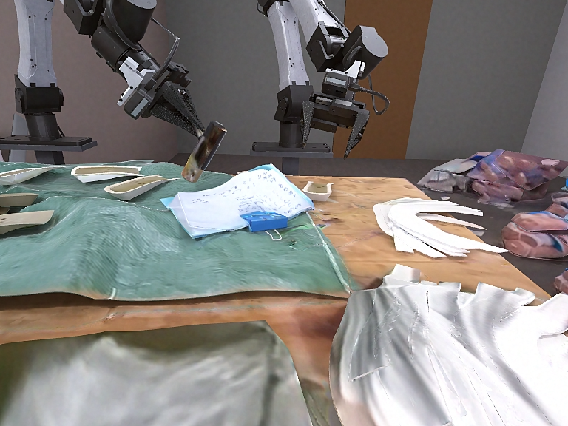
[request] Give me the range from the camera to the surface at (313, 320).
[reply] The estimated depth of the surface at (313, 320) from the camera is 29.3cm.
[request] What's the depth of the white strips at pixel (404, 211) in this frame?
[reply] The distance from the camera to the white strips at pixel (404, 211) is 51.3cm.
[request] Which of the surface at (329, 61) and the surface at (92, 367) is at the front, depth-wise?
[reply] For the surface at (329, 61) versus the surface at (92, 367), closer to the camera is the surface at (92, 367).
[request] Farther one, the surface at (225, 363) or the surface at (49, 83)?
[reply] As for the surface at (225, 363) and the surface at (49, 83), the farther away is the surface at (49, 83).
[request] Please report the distance between the lens and the surface at (100, 408).
[reply] From where the picture was taken, the surface at (100, 408) is about 18.2cm away.
[request] What is the Euclidean distance between the surface at (92, 367) and the white strips at pixel (404, 211)?
[reply] The surface at (92, 367) and the white strips at pixel (404, 211) are 44.4cm apart.
